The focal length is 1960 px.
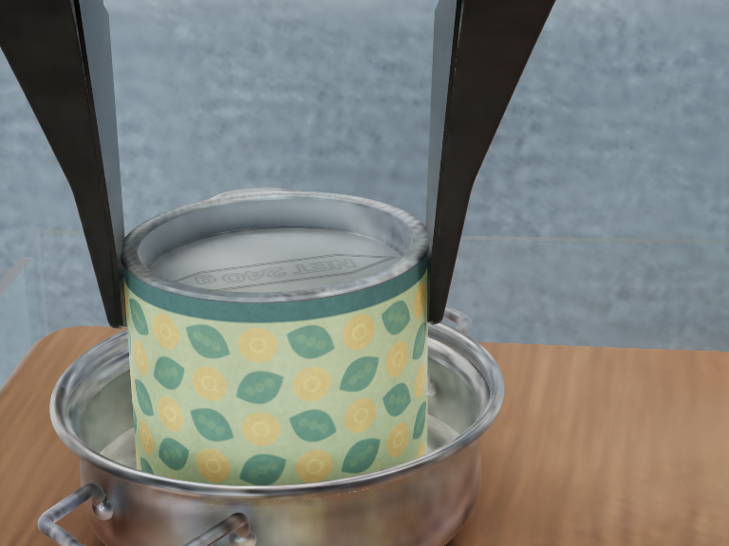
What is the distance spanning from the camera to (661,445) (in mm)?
472

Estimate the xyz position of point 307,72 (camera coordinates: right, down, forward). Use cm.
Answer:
(-2.1, -7.2, 70.2)

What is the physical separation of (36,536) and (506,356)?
0.144 metres

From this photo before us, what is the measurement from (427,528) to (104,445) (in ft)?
0.288

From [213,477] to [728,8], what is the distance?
0.334 meters

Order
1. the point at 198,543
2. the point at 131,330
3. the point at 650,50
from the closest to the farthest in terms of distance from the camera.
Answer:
the point at 198,543 < the point at 131,330 < the point at 650,50

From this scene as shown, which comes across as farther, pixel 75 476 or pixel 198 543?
pixel 75 476

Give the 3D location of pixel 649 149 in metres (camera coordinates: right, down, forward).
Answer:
(0.100, -0.044, 0.690)

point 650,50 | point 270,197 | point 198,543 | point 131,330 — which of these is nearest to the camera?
point 198,543

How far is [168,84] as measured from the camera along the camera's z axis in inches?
28.02

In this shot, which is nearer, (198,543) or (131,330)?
(198,543)

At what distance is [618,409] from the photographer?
1.612ft

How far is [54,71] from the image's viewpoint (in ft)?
1.235

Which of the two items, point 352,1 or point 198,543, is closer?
point 198,543

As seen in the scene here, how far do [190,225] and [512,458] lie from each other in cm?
9.6

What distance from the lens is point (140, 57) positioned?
2.332 ft

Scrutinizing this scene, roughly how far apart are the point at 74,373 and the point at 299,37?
27.9 cm

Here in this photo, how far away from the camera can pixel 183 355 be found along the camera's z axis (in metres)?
0.403

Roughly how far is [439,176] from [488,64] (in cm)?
2.9

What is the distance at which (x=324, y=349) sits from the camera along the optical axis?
399 mm

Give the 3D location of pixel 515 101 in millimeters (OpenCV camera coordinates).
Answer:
(54, -61, 693)

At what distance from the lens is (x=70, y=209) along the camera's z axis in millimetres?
731

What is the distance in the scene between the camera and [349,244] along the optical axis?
44.2cm
